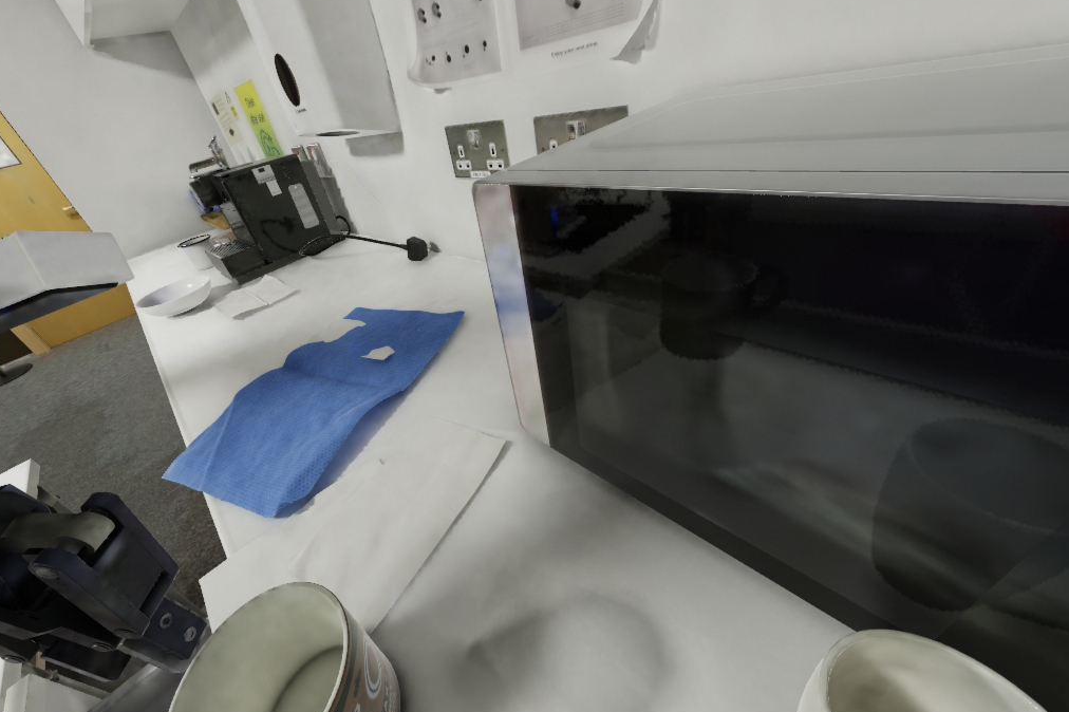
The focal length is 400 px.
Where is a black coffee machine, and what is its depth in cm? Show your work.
Position in the image: (274, 220)
Opposite edges: (229, 225), (325, 190)
Apparent size = √((325 − 229)² + (225 − 190)²) = 102 px
True size ≈ 27.2 cm
Distance = focal length × true size / apparent size = 400 × 27.2 / 102 = 106.7 cm
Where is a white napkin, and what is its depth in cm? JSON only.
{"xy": [369, 534], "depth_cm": 35.6}
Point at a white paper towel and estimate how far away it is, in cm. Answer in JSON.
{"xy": [279, 549], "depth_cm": 36.3}
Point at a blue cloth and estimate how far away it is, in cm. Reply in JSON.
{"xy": [308, 394], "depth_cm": 54.4}
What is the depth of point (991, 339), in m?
0.13
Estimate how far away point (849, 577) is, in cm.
21.1
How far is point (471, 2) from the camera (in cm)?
54.1
